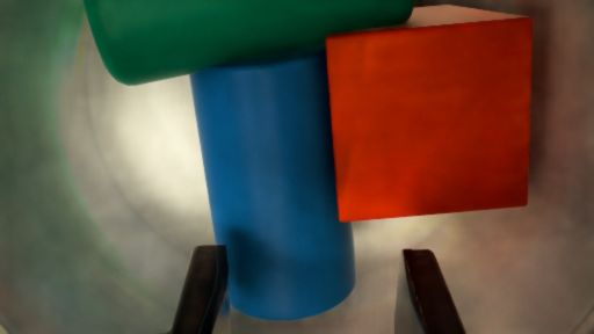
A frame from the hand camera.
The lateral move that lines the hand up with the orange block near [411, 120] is 0.020 meters to the right.
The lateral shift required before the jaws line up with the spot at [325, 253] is 0.003 meters to the right.
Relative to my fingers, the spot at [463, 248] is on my right.
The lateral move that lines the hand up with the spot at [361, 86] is 0.009 meters to the right.
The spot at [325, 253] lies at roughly 0.144 meters from the camera.
